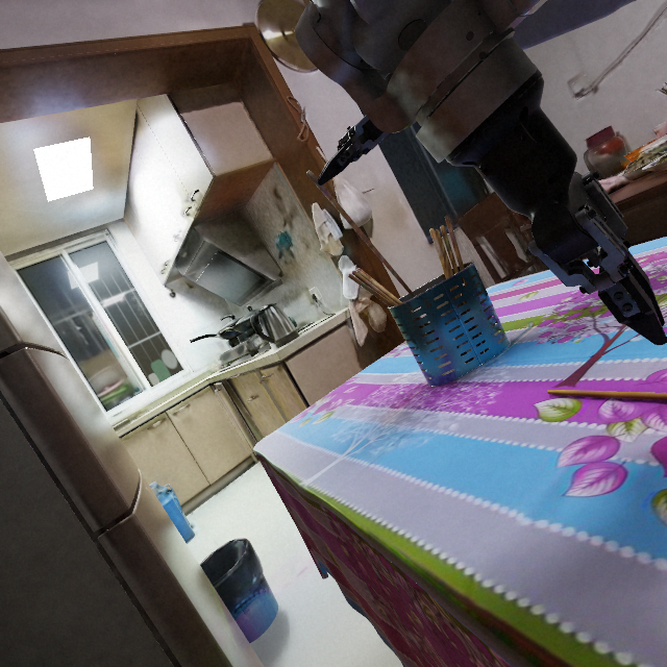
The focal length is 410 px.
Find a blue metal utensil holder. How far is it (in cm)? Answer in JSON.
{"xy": [446, 350], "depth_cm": 60.0}
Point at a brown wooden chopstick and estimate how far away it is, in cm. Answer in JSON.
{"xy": [640, 396], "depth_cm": 35.1}
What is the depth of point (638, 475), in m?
0.281
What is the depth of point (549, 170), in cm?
24.9
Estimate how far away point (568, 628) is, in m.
0.213
